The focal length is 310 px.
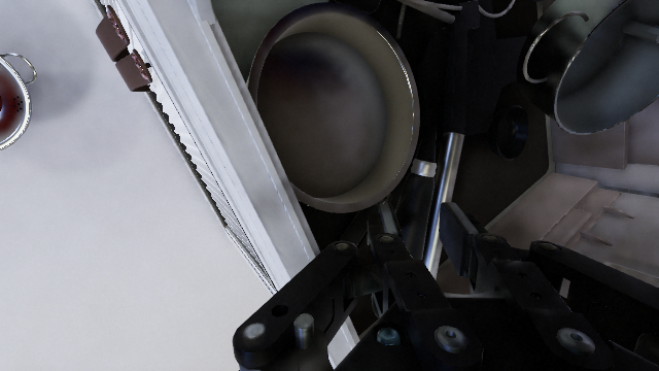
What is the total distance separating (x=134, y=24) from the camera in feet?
0.41

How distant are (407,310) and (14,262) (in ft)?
1.41

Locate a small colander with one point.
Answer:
[12,116]

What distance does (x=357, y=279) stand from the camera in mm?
117

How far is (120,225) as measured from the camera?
364 mm

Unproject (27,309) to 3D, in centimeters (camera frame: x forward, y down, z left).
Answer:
(33.3, 13.5, 32.8)

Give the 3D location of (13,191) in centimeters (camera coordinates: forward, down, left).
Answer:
(31.1, 0.6, 32.0)

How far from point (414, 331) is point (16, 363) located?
47.7cm

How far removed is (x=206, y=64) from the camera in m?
0.10

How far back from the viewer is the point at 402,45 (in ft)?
0.60

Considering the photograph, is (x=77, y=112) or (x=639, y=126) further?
(x=77, y=112)

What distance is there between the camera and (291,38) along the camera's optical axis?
5.71 inches

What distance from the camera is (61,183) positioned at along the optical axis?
0.33 metres

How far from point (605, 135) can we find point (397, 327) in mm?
278

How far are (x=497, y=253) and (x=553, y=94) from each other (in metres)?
0.11

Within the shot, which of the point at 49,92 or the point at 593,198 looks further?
the point at 49,92

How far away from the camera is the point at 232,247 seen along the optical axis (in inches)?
17.22

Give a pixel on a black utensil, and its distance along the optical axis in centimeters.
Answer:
[411,210], 16.8 centimeters

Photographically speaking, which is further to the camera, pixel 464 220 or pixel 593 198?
pixel 593 198
